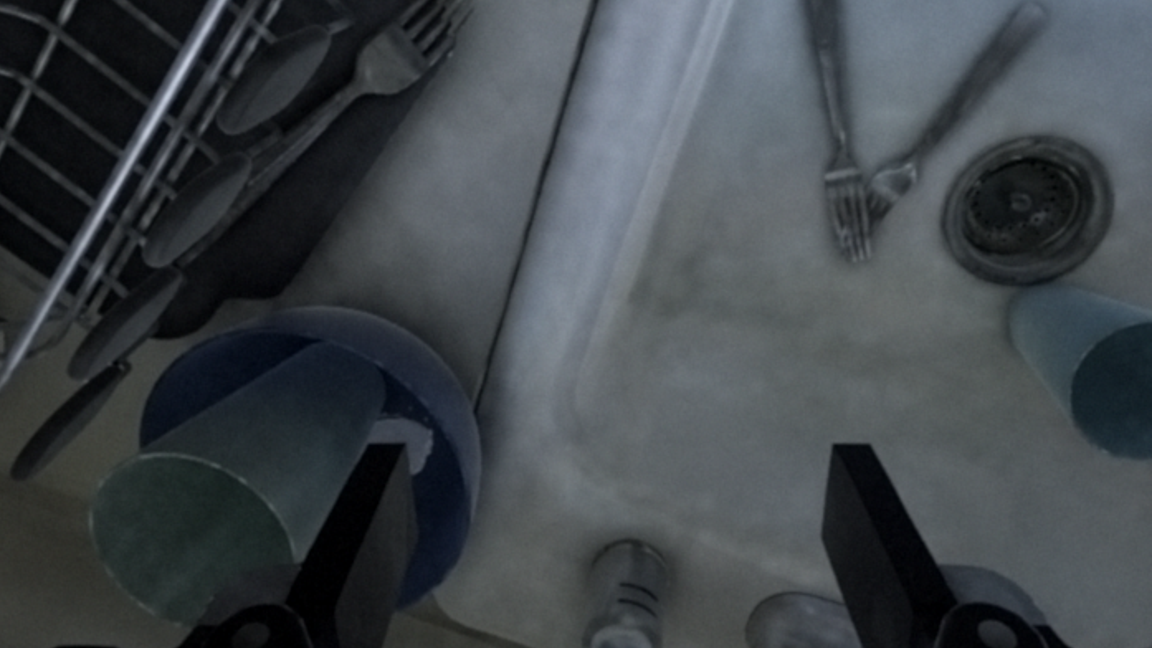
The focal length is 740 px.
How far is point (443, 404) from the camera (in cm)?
34.9
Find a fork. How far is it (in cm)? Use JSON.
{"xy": [843, 169], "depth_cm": 53.1}
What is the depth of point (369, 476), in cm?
12.1
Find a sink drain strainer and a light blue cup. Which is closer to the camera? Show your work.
Sink drain strainer: at (1020, 215), depth ≈ 55.7 cm
Light blue cup: at (1142, 382), depth ≈ 48.7 cm
Depths: 48.7 < 55.7
Closer: light blue cup
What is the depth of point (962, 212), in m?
0.579
